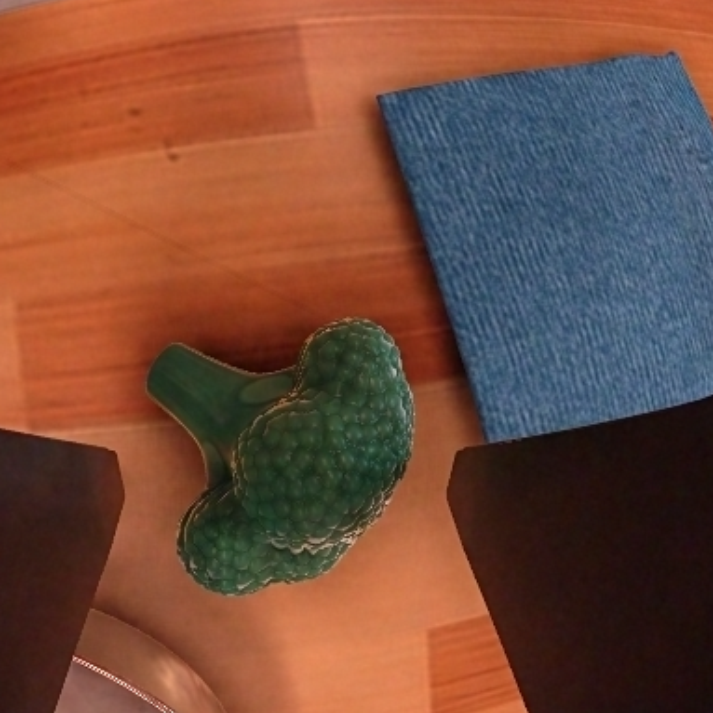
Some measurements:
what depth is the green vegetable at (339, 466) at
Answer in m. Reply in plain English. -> It's roughly 0.085 metres from the lens.
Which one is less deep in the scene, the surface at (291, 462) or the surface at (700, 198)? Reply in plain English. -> The nearer one is the surface at (291, 462).
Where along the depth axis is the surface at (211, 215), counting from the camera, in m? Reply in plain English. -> Around 0.115 metres.
